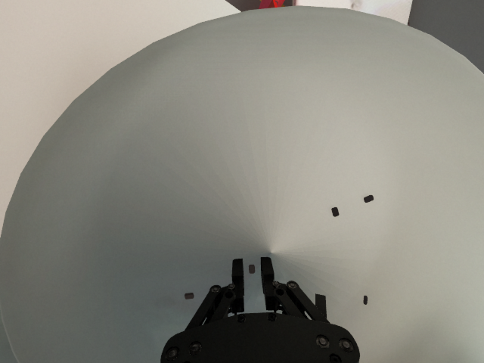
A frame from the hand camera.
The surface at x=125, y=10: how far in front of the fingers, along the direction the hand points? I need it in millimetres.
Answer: approximately 106 mm
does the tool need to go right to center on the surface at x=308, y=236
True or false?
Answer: true
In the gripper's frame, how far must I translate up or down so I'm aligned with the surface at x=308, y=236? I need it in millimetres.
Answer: up 23 mm
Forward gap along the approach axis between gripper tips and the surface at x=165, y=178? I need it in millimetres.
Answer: approximately 11 mm
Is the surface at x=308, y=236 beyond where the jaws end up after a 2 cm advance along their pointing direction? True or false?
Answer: false
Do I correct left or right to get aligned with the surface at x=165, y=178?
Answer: left
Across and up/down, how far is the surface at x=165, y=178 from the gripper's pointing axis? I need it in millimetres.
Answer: left 62 mm; up 71 mm
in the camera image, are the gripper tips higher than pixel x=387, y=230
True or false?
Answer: false
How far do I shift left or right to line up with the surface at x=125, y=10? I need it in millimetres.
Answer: left 116 mm
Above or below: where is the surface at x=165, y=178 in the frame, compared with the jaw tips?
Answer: above
